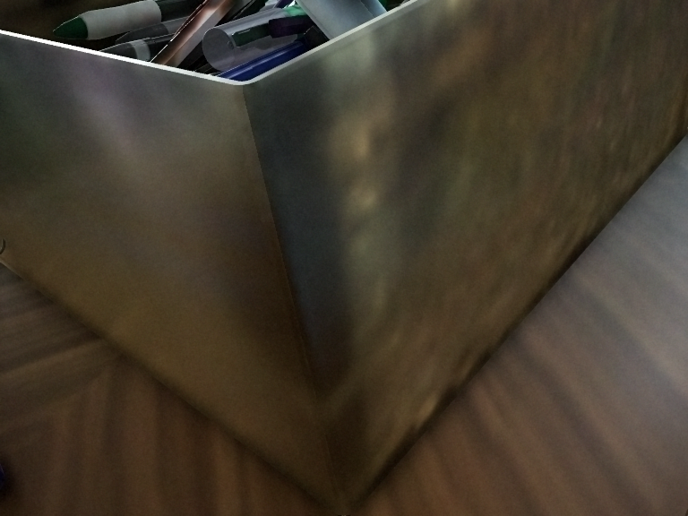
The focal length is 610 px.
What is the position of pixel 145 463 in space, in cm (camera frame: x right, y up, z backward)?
(-5.3, -5.5, -16.4)

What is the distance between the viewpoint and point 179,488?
6.18 inches

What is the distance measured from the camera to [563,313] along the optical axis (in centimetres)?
19.1

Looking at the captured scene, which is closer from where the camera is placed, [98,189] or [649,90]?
[98,189]

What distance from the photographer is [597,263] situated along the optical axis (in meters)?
0.21

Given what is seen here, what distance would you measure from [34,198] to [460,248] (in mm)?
115

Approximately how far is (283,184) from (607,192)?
0.526 feet

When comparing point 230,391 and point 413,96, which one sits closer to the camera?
point 413,96

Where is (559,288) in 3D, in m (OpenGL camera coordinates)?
(0.070, -0.010, -0.200)

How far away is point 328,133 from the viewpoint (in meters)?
0.09

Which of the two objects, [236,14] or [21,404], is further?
[236,14]

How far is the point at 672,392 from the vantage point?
6.44 inches

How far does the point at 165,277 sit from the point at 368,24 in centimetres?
7.2

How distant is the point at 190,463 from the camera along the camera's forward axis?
0.16 meters

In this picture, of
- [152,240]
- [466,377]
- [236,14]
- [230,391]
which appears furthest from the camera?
[236,14]

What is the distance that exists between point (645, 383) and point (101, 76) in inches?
6.01

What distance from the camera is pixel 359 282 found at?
0.12 m

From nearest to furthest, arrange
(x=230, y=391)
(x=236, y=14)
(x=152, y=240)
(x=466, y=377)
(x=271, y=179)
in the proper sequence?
(x=271, y=179), (x=152, y=240), (x=230, y=391), (x=466, y=377), (x=236, y=14)

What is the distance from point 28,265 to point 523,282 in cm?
17.2

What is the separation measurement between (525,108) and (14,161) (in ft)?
0.43

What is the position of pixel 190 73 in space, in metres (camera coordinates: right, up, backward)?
(-0.022, 0.026, -0.087)

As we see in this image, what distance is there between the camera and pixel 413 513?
145mm

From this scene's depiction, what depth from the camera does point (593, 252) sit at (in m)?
0.21
